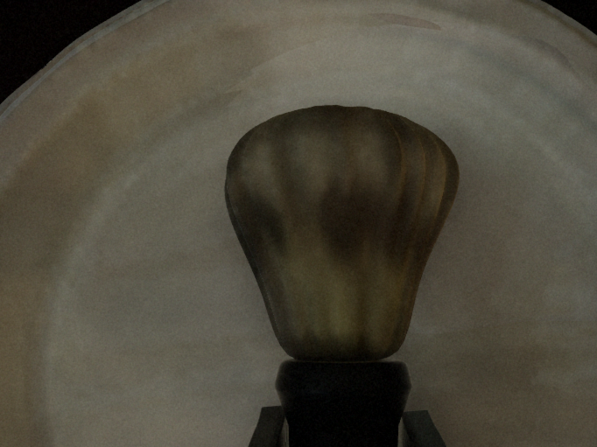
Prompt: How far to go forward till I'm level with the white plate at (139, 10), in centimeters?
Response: 4.8 cm

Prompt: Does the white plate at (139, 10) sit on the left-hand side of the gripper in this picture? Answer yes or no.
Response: Yes

